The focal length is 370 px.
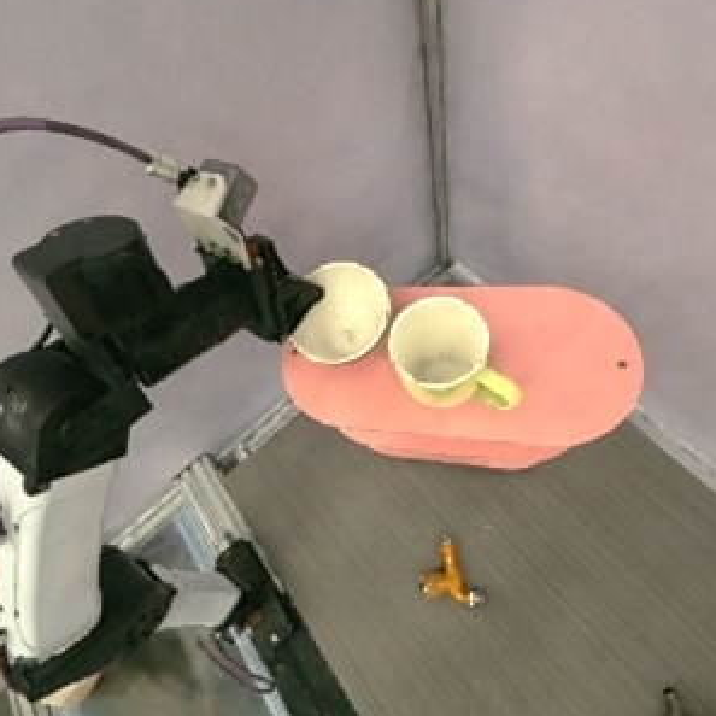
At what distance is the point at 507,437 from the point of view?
1.195 ft

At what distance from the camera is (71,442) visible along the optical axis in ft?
0.78

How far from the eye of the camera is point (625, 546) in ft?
1.91

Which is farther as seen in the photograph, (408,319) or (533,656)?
(533,656)

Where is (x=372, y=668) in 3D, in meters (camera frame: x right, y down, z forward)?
(0.032, 0.552, 0.615)

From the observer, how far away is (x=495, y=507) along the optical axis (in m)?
0.66

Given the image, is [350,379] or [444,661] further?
[444,661]

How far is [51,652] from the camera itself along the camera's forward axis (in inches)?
11.73

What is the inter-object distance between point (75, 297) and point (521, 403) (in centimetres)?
38.0

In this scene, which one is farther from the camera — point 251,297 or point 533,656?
point 533,656

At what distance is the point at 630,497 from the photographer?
0.61 meters

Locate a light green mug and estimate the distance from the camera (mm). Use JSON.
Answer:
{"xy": [430, 348], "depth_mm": 399}

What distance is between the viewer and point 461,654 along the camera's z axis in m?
0.59

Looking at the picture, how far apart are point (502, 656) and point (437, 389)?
58.1 cm

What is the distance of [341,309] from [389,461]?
1.323ft

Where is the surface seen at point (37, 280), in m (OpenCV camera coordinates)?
(-0.178, -0.041, 0.218)

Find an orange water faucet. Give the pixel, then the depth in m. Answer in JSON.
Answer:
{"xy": [452, 577], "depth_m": 0.612}

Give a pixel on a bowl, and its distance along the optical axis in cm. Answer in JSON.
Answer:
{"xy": [353, 319], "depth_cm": 45.2}

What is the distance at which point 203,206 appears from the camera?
274 millimetres

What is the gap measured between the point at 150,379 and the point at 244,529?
0.59m
